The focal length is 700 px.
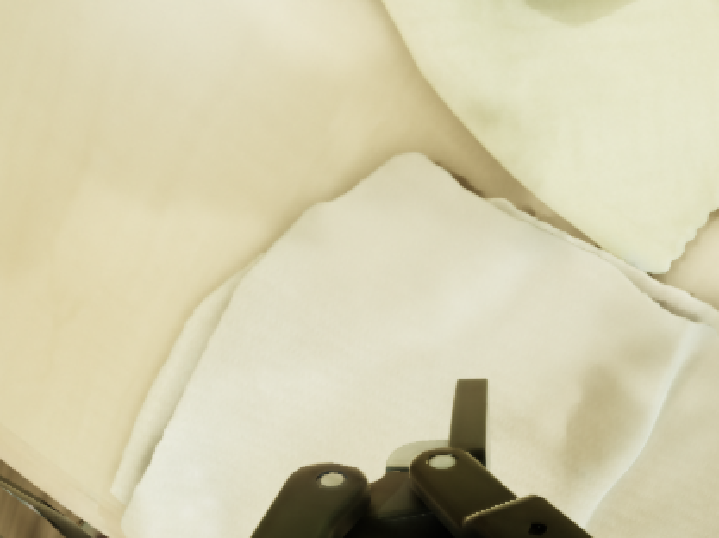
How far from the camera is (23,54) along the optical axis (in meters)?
0.269

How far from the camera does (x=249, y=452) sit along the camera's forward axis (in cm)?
27.4

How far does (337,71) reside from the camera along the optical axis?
25.1 centimetres

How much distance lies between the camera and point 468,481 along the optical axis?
108mm

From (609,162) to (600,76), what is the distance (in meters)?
0.031

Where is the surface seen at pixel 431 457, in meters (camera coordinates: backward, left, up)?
(-0.118, -0.012, -0.033)

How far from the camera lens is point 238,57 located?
255 mm

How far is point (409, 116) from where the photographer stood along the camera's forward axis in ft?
0.820

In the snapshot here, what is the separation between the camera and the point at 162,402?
0.283 m

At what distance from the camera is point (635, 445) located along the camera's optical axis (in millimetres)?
231

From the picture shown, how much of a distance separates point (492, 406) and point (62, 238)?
0.621 ft

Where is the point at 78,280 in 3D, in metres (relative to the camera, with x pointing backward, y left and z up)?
(-0.284, 0.121, -0.005)

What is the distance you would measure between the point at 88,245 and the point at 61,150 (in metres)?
0.041

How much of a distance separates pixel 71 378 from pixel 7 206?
0.260 ft

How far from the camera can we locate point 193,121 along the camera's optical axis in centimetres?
26.3

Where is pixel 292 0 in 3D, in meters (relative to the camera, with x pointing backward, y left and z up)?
(-0.248, 0.028, 0.099)

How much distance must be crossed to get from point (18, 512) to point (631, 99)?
1.432 m

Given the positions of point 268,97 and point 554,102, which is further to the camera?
point 268,97

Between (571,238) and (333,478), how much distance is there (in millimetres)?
145
